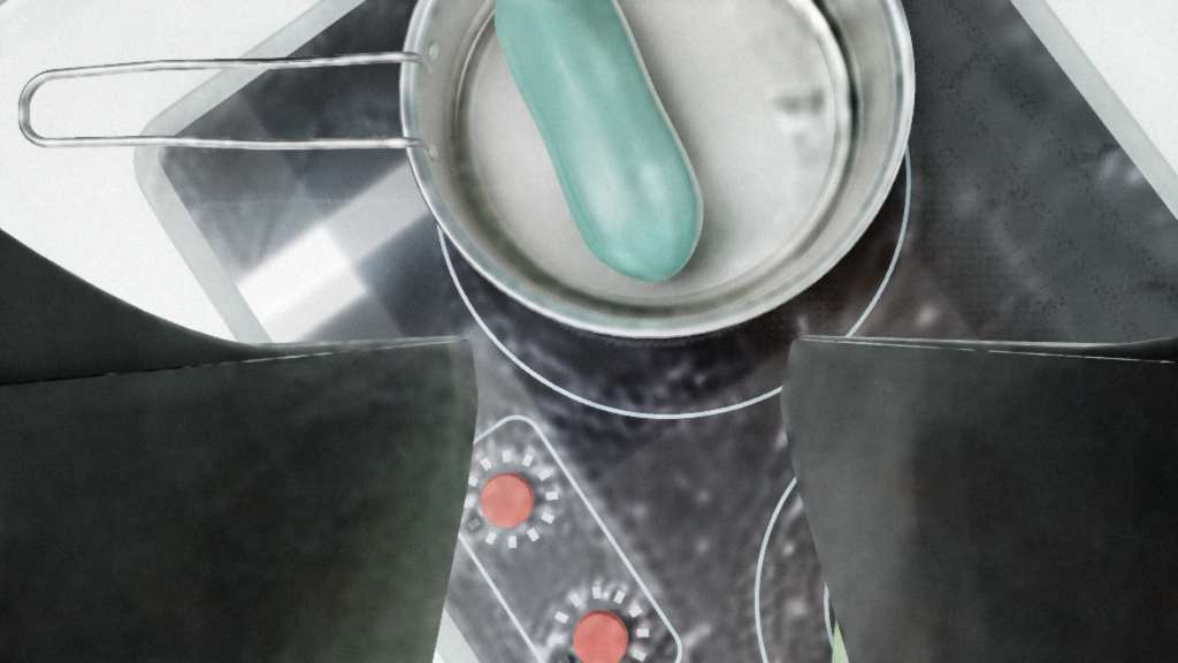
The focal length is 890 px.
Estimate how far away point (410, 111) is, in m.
0.18
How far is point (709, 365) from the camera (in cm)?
19.9
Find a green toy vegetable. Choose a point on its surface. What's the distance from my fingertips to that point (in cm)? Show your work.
Where the fingertips would meet: pixel (630, 366), depth ~ 11.4 cm
Green toy vegetable: pixel (655, 207), depth ~ 17.2 cm
Ahead = object depth - fingertip depth = 17.2 - 11.4 = 5.8 cm
Right of the fingertips ~ 0.8 cm
Down from the fingertips ~ -2.9 cm
Distance = sqrt(ahead**2 + right**2 + down**2) = sqrt(5.8**2 + 0.8**2 + (-2.9)**2) = 6.5 cm
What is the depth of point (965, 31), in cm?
19.8
